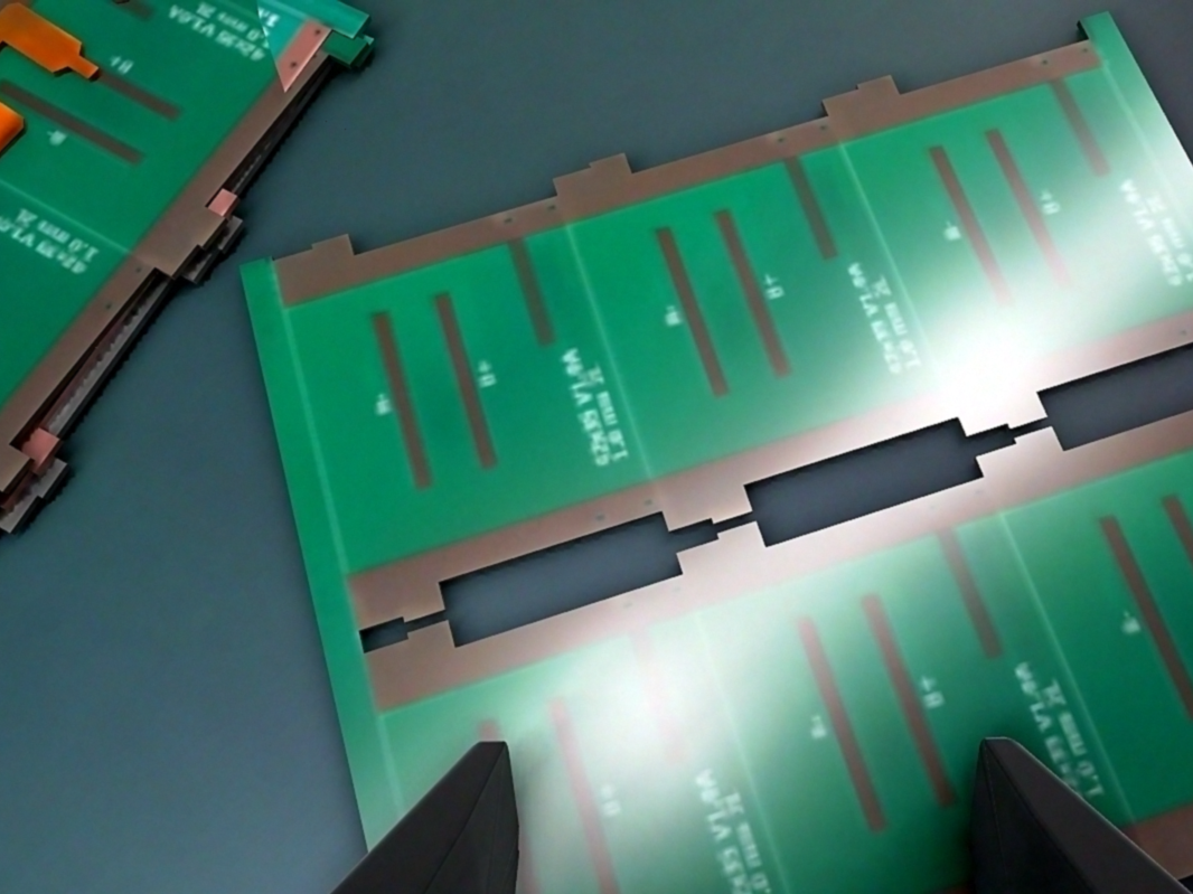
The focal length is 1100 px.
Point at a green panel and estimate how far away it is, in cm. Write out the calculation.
Pixel: (287, 21)
Edges: (269, 46), (364, 13)
Apparent size = sqrt((364 - 269)^2 + (46 - 13)^2) = 101 px
True size: about 1.3 cm
Depth = focal length * true size / apparent size = 1100 * 1.3 / 101 = 14.2 cm
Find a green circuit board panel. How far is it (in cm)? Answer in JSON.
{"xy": [471, 394], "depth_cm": 12.8}
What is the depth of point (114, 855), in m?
0.115
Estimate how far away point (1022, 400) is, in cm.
12.6
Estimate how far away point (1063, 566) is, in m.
0.120
